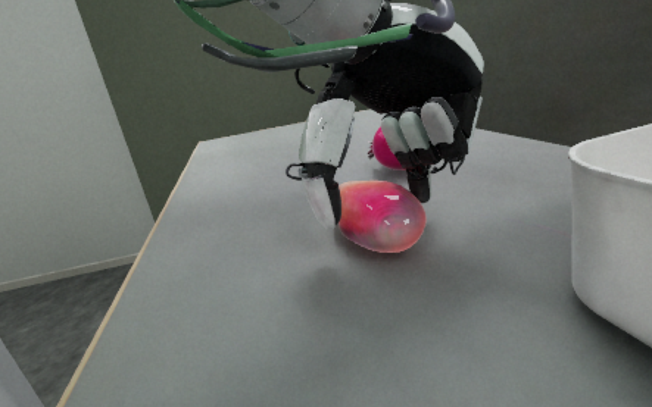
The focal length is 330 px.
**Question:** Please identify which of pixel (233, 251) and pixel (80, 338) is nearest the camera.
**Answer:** pixel (233, 251)

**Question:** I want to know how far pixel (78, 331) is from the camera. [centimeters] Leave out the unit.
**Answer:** 145.6

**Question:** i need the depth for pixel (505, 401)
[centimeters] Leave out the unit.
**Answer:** 16.8

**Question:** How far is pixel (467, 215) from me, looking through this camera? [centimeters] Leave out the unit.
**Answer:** 35.0

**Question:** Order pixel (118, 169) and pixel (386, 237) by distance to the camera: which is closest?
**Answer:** pixel (386, 237)

